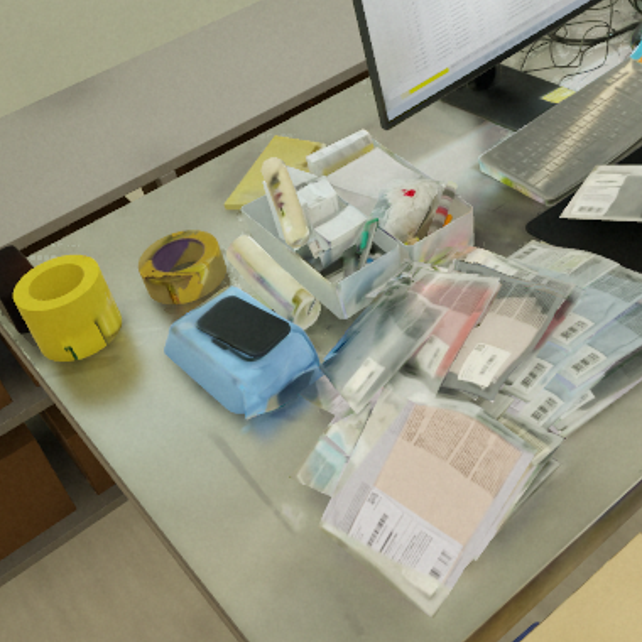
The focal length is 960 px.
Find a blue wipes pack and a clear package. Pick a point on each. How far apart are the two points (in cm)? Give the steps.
Blue wipes pack: at (277, 353), depth ≈ 120.7 cm
Clear package: at (489, 364), depth ≈ 111.7 cm
Offset in the image plane ≈ 25.9 cm
Depth offset = 120.7 − 111.7 = 9.0 cm
Distance = √(offset in the image plane² + depth offset²) = √(25.9² + 9.0²) = 27.4 cm
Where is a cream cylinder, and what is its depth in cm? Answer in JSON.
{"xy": [288, 296], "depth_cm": 129.2}
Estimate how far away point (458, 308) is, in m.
1.19
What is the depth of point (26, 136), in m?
2.05
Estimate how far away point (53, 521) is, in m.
2.10
